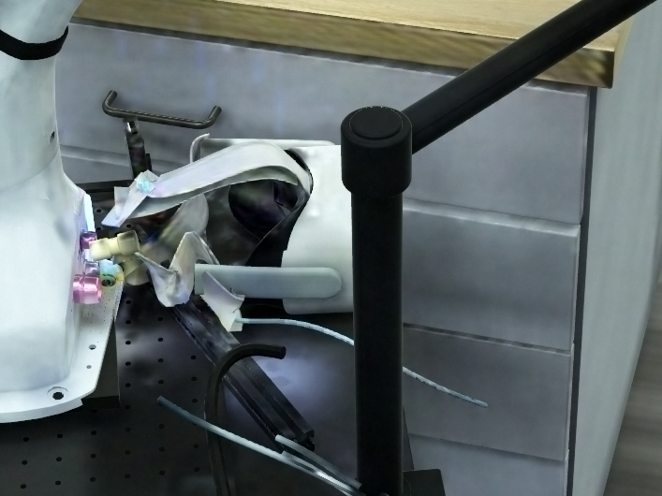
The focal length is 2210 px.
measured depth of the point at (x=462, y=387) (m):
2.14
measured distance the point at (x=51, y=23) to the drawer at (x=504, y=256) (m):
0.61
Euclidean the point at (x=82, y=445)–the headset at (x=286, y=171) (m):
0.28
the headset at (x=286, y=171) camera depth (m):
1.76
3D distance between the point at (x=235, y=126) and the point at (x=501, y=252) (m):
0.27
